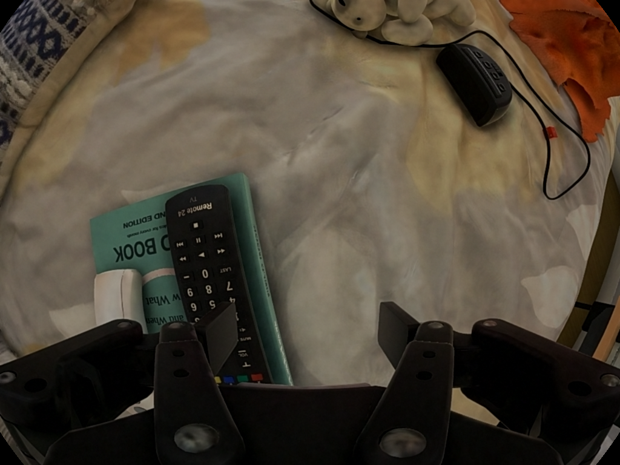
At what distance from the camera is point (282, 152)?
8.39 inches

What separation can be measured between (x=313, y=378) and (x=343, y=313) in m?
0.068

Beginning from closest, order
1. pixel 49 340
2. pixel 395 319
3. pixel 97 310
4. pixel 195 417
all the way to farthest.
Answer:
pixel 195 417, pixel 395 319, pixel 97 310, pixel 49 340

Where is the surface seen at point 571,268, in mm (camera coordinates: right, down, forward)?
(365, 50, 217)

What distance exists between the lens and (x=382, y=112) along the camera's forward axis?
0.199m

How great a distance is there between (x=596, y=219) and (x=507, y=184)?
0.278m

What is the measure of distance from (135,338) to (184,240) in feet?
0.333

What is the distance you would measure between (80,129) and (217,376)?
29.8cm

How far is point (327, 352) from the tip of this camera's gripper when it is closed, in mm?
105

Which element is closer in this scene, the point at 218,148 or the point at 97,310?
the point at 97,310

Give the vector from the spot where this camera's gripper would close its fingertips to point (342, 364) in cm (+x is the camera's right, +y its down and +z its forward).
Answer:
(3.1, 7.3, 8.1)

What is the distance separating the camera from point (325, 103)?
0.210m

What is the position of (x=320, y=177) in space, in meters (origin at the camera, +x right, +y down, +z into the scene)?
(0.009, -0.044, 0.201)

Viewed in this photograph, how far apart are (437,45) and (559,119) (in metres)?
0.231

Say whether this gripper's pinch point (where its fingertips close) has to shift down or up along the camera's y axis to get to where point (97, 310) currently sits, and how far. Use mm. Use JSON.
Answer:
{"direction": "down", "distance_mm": 19}

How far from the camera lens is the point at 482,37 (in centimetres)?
21.3

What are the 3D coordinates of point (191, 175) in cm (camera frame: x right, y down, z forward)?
(-10.5, -5.1, 20.4)

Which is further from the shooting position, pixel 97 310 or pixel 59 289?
pixel 59 289

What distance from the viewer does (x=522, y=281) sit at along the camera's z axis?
21.7 cm

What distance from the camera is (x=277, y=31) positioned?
0.688 feet

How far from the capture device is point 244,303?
0.514ft

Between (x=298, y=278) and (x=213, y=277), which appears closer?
(x=213, y=277)

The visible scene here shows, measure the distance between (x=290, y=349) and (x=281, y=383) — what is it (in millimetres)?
37

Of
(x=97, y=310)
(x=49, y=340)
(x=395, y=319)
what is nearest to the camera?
(x=395, y=319)

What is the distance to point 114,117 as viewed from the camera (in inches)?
7.59

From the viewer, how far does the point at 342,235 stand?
20.5 centimetres

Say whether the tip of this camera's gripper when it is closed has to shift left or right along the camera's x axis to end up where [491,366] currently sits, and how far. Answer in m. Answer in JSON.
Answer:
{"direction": "right", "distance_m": 0.059}
